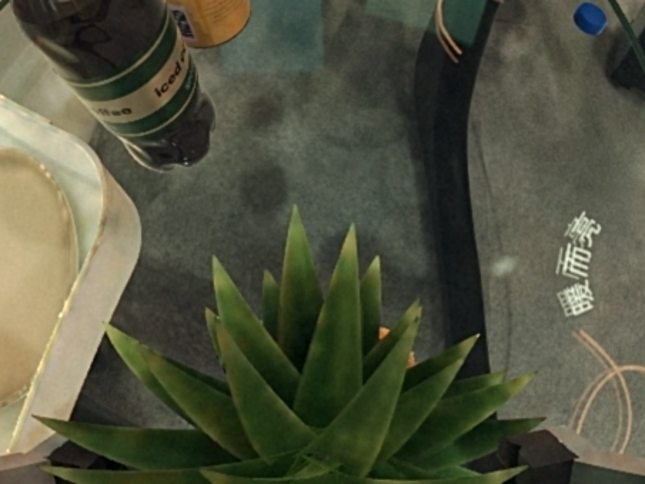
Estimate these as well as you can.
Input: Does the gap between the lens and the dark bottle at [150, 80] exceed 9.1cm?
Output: Yes
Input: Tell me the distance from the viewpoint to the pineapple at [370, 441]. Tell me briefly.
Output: Roughly 5.7cm from the viewpoint.
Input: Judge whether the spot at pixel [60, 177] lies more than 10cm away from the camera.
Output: Yes
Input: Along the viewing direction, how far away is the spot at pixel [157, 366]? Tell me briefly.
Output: Depth: 7.0cm.
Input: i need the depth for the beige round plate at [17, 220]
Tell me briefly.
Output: 28.7cm, roughly.
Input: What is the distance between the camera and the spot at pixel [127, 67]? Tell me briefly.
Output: Roughly 17.6cm.
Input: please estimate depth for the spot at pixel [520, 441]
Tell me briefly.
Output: 7.7cm, roughly.
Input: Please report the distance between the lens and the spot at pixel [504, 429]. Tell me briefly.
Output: About 9.5cm from the camera.
